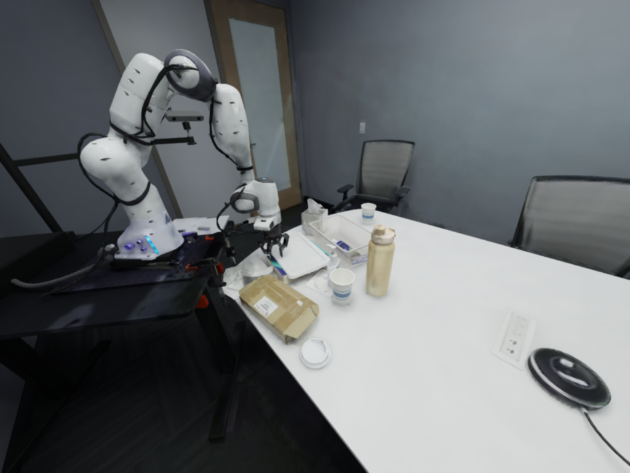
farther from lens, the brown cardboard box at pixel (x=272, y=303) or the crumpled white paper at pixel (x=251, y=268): the crumpled white paper
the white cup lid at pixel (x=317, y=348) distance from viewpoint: 632 millimeters
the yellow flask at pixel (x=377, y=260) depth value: 734 millimeters
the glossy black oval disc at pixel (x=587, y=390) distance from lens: 496 millimeters
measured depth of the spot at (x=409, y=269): 947 millimeters
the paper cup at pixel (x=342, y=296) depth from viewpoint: 757 millimeters
